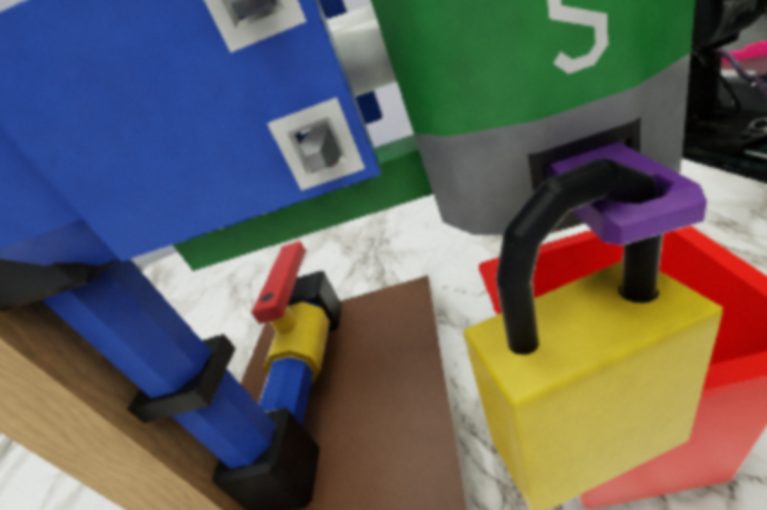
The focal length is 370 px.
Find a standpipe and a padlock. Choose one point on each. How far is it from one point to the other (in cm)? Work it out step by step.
Standpipe: at (120, 156), depth ≈ 7.7 cm
Padlock: at (586, 406), depth ≈ 7.0 cm
Offset in the image plane ≈ 10.5 cm
Depth offset = 7.7 − 7.0 = 0.7 cm
Total distance = √(offset in the image plane² + depth offset²) = √(10.5² + 0.7²) = 10.5 cm
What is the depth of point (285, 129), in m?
0.075
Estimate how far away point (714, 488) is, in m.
0.160
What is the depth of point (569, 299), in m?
0.079
